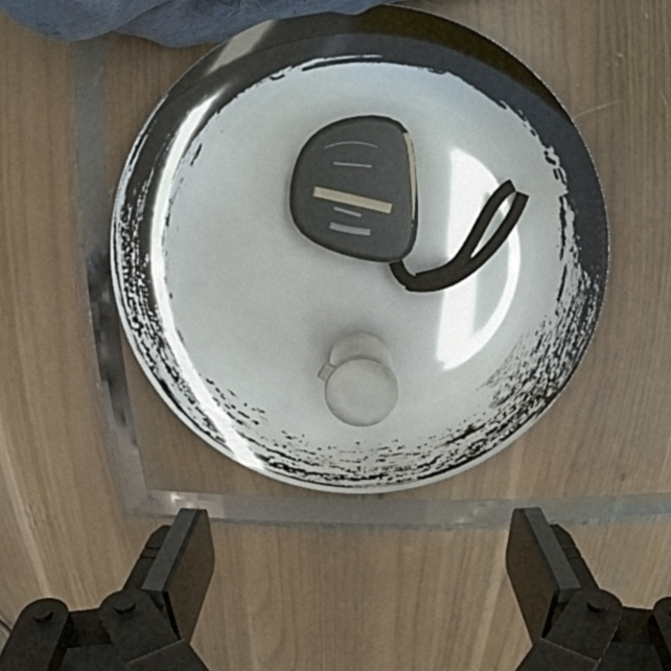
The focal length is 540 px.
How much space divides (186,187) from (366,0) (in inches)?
5.10

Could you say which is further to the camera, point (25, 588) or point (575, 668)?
point (25, 588)

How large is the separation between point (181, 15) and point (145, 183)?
0.088 metres

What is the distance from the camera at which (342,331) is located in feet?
0.952

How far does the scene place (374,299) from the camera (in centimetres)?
28.5

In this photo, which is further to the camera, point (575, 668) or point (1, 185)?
point (1, 185)

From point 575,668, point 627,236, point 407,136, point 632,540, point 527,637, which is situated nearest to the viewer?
point 575,668

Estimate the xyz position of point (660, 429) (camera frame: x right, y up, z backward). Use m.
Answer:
(0.208, -0.057, -0.301)

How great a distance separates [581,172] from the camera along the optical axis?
250mm

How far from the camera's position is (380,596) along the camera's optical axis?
1.120ft

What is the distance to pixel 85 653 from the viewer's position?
9.3 cm

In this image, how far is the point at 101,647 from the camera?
9.3cm

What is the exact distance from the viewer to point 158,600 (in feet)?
0.351

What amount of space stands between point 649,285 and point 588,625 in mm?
246

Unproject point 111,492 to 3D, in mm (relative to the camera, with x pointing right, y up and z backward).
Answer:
(-149, -101, -328)

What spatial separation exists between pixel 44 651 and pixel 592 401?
0.992 feet

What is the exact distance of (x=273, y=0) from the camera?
0.726 feet
